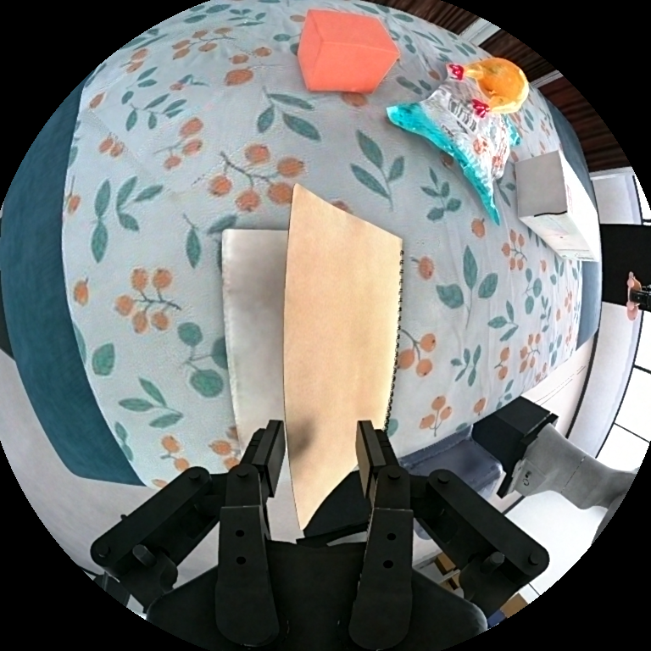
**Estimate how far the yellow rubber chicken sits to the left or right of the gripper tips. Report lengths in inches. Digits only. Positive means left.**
-6.4

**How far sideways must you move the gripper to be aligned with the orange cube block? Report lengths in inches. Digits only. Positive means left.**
-0.7

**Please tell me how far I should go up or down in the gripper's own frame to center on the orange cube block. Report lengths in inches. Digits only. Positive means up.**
11.0

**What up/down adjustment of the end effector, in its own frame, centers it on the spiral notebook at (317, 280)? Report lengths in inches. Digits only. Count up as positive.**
3.2

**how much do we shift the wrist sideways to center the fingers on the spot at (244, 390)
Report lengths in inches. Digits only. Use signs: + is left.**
2.6

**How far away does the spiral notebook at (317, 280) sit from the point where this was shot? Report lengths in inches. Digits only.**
4.2

